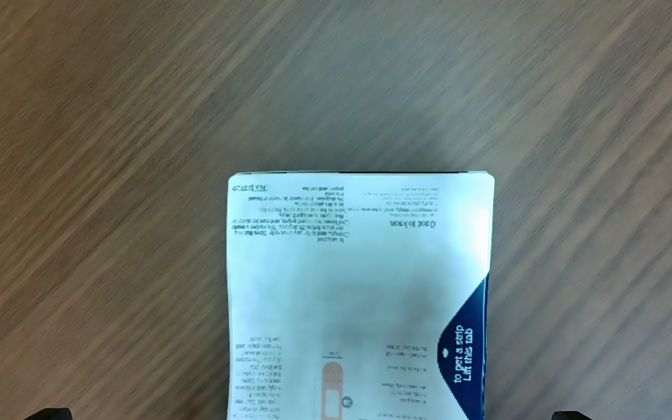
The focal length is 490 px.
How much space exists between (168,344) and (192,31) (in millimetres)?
125

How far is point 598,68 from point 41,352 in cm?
23.9

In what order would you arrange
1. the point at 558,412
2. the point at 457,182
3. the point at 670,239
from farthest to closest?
the point at 670,239
the point at 457,182
the point at 558,412

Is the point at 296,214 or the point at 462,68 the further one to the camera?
the point at 462,68

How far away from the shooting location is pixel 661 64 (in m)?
0.18

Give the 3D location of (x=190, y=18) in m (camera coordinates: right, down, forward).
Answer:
(-0.059, -0.078, 0.196)

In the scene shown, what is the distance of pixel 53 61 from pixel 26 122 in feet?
0.09

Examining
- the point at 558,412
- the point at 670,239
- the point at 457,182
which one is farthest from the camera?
the point at 670,239

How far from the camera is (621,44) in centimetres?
18.4

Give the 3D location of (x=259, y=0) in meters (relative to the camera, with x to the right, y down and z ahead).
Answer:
(-0.031, -0.084, 0.195)

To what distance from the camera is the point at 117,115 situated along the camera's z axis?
0.20 m

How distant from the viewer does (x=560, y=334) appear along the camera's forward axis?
0.581ft

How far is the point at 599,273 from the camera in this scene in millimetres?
178

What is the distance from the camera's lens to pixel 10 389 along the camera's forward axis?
188 mm

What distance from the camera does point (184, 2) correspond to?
0.20 meters

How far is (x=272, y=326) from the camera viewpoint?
0.482 ft

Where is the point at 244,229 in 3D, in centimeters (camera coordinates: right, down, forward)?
(-2.8, 0.6, 14.7)

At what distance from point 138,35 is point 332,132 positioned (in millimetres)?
91

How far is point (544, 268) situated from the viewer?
0.18 metres

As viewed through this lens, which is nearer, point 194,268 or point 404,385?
point 404,385

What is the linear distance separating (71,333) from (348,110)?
5.50 inches

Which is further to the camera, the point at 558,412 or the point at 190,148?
the point at 190,148

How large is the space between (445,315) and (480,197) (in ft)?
0.12
